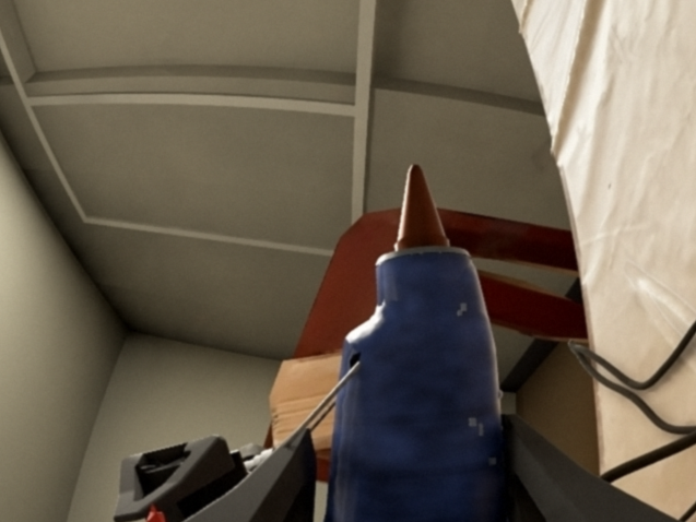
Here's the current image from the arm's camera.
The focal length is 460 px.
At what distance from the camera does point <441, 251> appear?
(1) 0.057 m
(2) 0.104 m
2

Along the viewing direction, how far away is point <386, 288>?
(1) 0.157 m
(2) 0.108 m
2

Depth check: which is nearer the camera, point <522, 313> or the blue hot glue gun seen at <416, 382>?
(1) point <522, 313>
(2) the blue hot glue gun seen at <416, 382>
2

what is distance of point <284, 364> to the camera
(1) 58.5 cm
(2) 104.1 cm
1

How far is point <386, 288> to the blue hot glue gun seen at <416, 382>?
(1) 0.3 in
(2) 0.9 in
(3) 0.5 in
2

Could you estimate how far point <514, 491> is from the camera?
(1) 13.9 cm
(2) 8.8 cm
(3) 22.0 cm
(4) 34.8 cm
2

